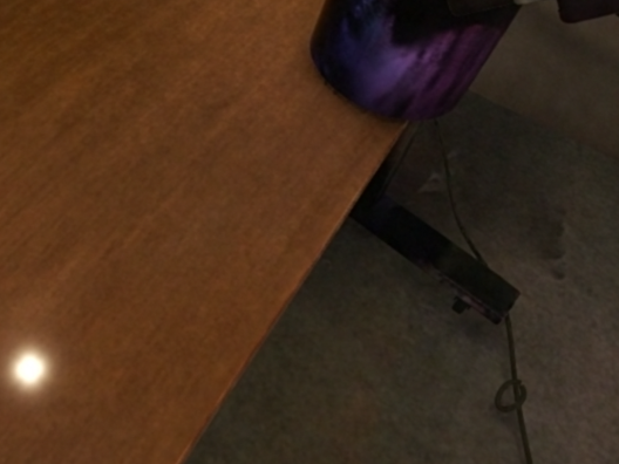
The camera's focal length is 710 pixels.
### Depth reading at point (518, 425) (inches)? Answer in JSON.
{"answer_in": 48.7}

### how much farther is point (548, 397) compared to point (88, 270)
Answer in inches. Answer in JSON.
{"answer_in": 40.9}

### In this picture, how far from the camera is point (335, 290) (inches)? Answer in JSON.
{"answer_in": 50.5}

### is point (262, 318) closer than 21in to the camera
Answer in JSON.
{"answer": true}

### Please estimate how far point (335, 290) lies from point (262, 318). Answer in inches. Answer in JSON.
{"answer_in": 40.4}

